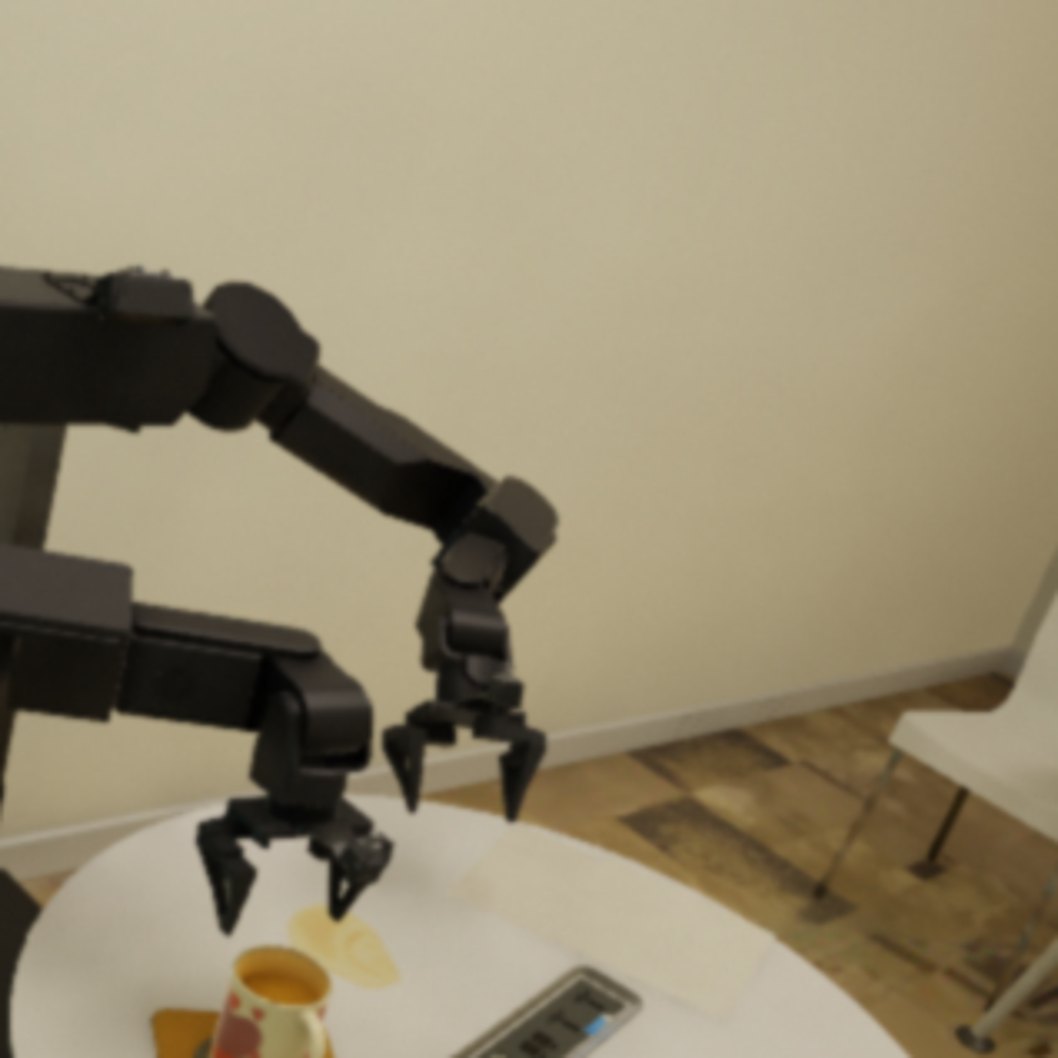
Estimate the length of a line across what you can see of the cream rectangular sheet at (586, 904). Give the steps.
Physical size ≈ 30.1 cm
Edge pixels: (482, 858), (740, 974)
Apparent size = √((740 − 482)² + (974 − 858)²) = 283 px
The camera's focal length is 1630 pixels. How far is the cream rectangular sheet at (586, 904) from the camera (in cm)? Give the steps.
Distance = focal length × physical size / apparent size = 1630 × 30.1 / 283 = 173.4 cm
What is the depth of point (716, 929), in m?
1.776
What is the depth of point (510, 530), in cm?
172.4
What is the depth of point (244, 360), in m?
1.639
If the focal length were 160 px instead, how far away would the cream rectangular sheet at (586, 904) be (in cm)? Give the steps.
Distance = focal length × physical size / apparent size = 160 × 30.1 / 283 = 17.0 cm
